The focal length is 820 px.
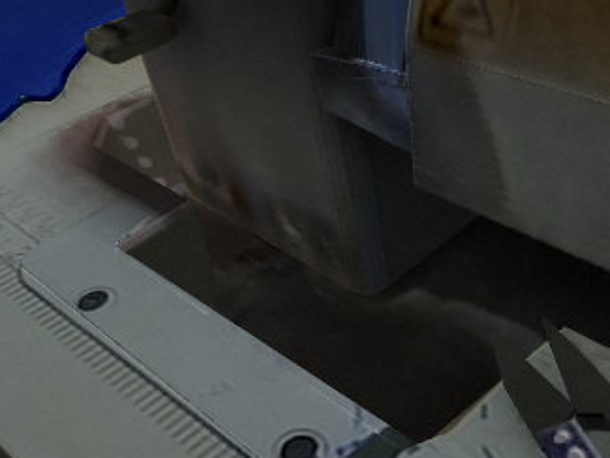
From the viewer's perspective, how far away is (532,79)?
0.16m

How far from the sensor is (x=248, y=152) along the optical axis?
0.904 ft

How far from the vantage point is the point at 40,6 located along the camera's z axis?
0.40m

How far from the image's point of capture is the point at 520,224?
0.601 ft

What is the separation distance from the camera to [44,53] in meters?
0.37

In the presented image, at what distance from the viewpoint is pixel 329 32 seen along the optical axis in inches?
8.52
